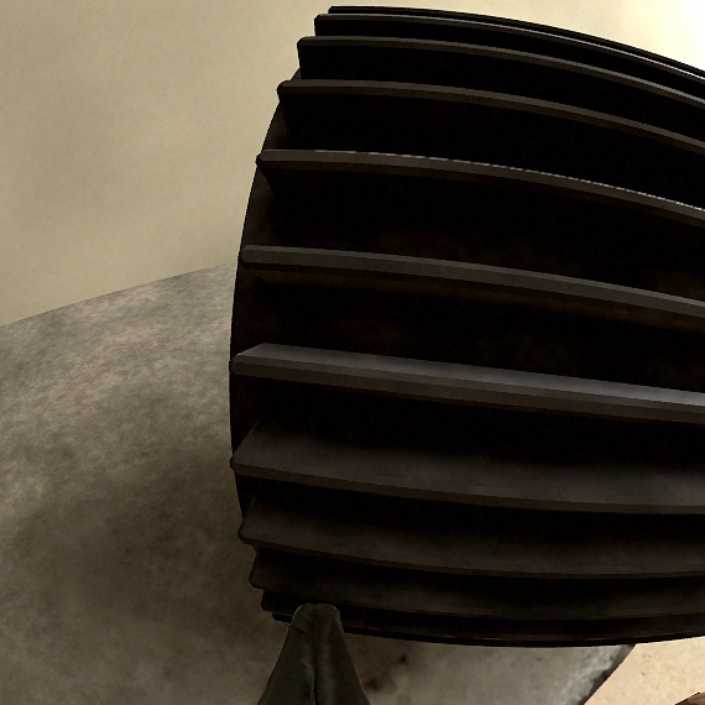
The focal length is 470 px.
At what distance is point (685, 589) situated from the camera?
0.317ft

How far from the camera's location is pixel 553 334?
0.092 metres

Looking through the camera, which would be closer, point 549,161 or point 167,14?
point 549,161

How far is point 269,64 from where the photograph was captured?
486 millimetres

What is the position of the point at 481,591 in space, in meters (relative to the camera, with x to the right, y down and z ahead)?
(0.032, 0.059, 0.103)

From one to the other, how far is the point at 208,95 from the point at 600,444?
21.20 inches

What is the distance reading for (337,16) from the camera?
4.12 inches

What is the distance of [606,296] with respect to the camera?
0.244ft

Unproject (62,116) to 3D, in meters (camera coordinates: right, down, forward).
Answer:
(-0.306, -0.253, 0.391)

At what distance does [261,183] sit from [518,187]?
5.6cm

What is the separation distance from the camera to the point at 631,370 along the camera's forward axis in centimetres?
9.0

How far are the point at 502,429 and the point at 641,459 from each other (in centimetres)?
3.6

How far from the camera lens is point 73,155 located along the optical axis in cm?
41.9

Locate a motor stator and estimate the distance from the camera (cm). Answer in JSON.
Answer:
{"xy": [522, 324], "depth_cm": 9.3}

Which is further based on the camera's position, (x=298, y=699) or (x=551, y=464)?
(x=551, y=464)

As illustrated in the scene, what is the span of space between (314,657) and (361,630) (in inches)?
2.87

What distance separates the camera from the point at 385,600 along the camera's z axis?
0.102 meters
